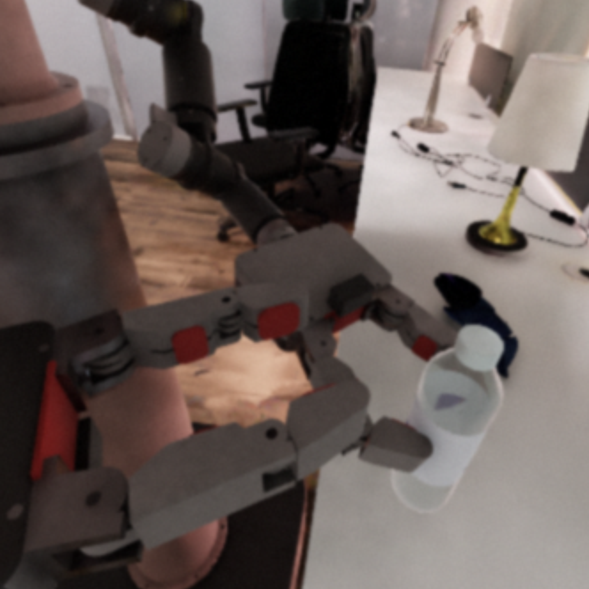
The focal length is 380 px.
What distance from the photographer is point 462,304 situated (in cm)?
58.1

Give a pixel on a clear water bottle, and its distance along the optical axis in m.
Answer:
[456, 405], 0.265 m

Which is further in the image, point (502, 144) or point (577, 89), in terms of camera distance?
point (502, 144)

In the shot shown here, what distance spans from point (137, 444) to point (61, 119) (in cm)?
36.7

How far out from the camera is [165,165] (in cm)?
42.7

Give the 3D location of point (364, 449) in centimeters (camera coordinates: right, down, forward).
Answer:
(5.8, 12.0, 30.3)

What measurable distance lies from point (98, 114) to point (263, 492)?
12.24 inches

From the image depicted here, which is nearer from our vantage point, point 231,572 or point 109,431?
point 109,431

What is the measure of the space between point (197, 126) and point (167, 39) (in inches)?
5.53

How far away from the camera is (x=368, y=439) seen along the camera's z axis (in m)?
0.304

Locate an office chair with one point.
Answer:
(258,164)

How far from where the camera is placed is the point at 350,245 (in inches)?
17.08

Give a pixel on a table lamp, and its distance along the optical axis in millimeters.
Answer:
[557,110], 556 millimeters

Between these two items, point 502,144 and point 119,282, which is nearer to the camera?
point 119,282

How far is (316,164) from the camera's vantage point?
2013mm

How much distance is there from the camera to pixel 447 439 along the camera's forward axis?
0.941 feet

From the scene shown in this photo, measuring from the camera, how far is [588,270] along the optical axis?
727 mm

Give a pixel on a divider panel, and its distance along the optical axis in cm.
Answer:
[501, 77], 158.4 cm

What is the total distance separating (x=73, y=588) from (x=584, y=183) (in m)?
1.442

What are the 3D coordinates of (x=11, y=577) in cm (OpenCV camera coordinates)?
(-10.1, 10.1, 16.0)

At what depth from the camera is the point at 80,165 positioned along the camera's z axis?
0.989 ft
